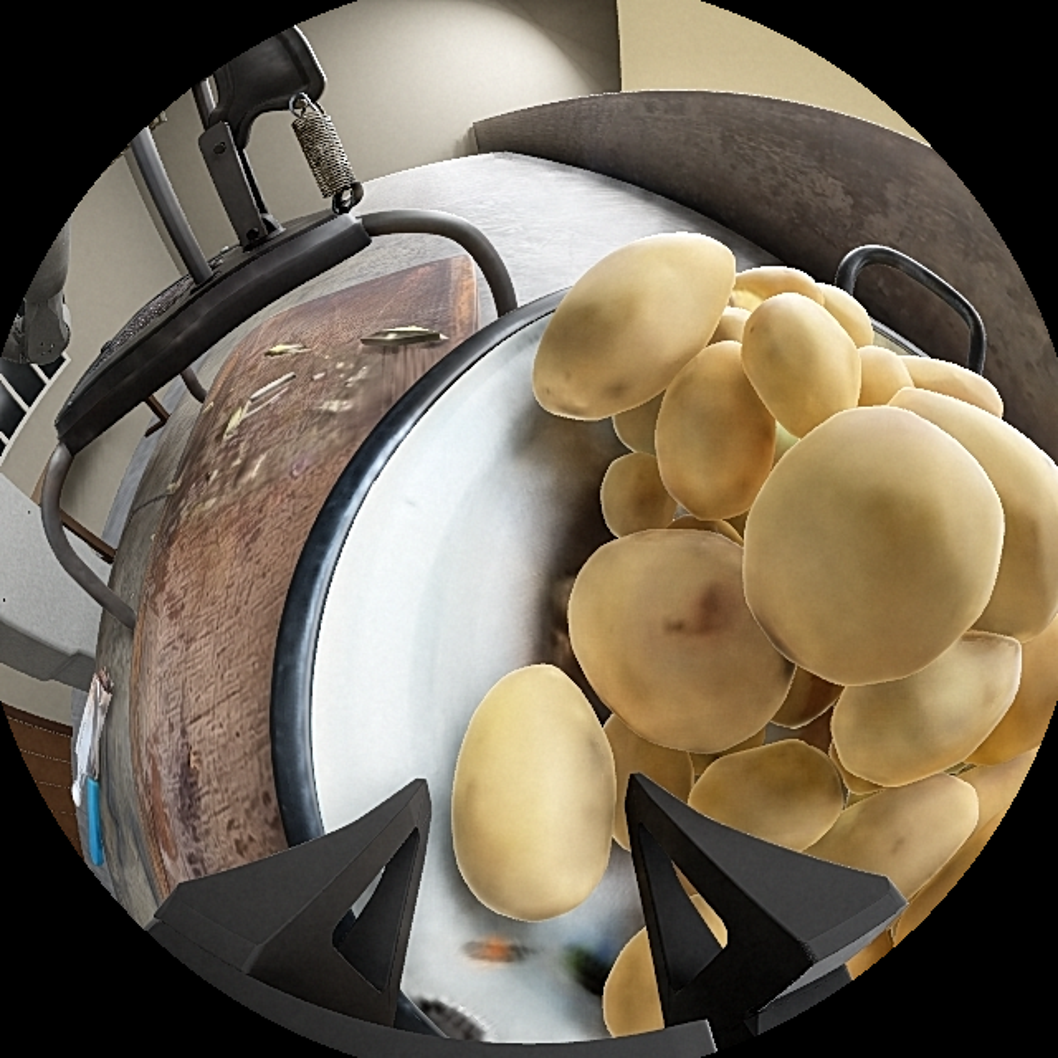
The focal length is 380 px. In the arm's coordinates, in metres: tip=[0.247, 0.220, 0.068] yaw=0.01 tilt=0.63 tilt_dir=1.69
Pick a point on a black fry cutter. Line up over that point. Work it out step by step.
Black fry cutter: pixel (207, 309)
Where the gripper would land: (536, 780)
Gap right in the image ≈ -0.148 m
Gap up in the image ≈ 0.171 m
Image right, in the arm's axes = (cos(yaw), sin(yaw)) = (cos(0.01), sin(0.01)) = (1.000, 0.010)
Image up, in the arm's axes = (-sin(yaw), cos(yaw)) = (-0.010, 1.000)
Move = gap right × image right + gap up × image up = -0.148 × (1.000, 0.010) + 0.171 × (-0.010, 1.000) = (-0.150, 0.170) m
Target = tip + move = (0.247, 0.220) + (-0.150, 0.170) = (0.097, 0.390) m
Length of the move = √((-0.150)² + 0.170²) = 0.227 m
Already lined up (within 0.02 m)? 0.227 ≥ 0.02, so no
